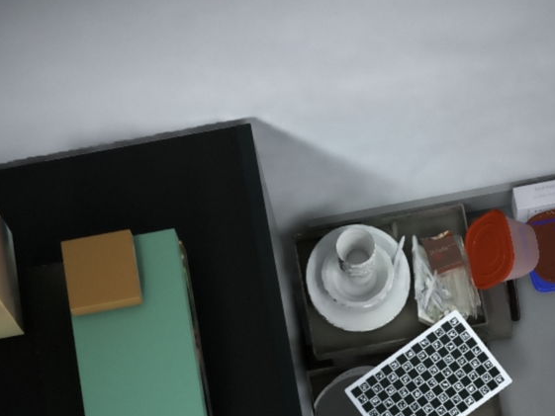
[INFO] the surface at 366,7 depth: 3.54 m
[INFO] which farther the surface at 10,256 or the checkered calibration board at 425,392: the checkered calibration board at 425,392
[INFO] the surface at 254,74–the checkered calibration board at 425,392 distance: 0.98 m
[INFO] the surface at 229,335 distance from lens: 3.76 m
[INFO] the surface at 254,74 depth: 3.73 m
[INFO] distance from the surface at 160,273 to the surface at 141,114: 0.34 m
